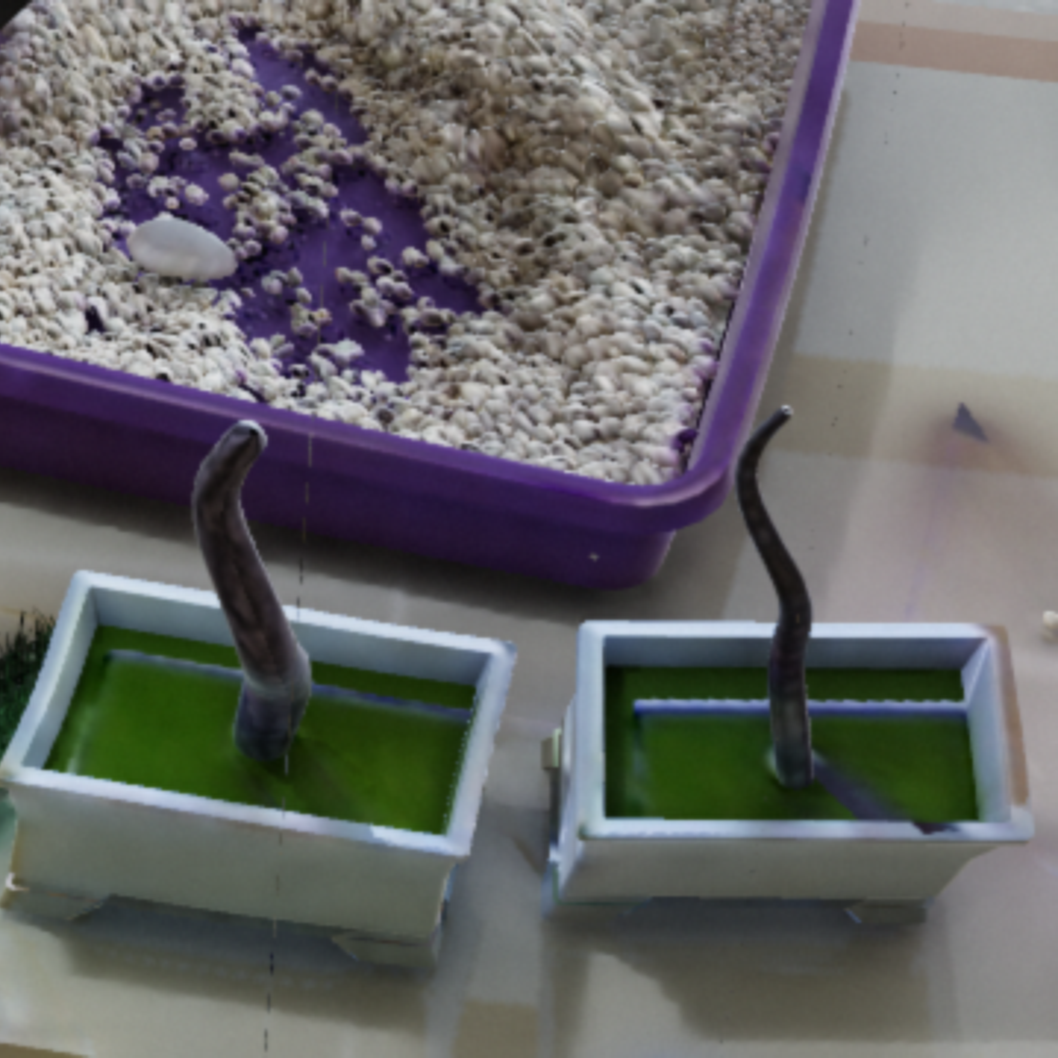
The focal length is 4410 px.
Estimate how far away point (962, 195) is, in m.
1.25
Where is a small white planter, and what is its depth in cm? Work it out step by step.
Pixel: (883, 753)
Endpoints: (576, 663), (1013, 667)
Size in pixels = sqrt((1013 - 576)^2 + (667 - 663)^2) = 437 px
Actual size: about 10.3 cm
Distance from the camera = focal length * actual size / size in pixels = 4410 * 10.3 / 437 = 103.9 cm
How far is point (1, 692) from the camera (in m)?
1.07
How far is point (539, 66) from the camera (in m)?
1.25
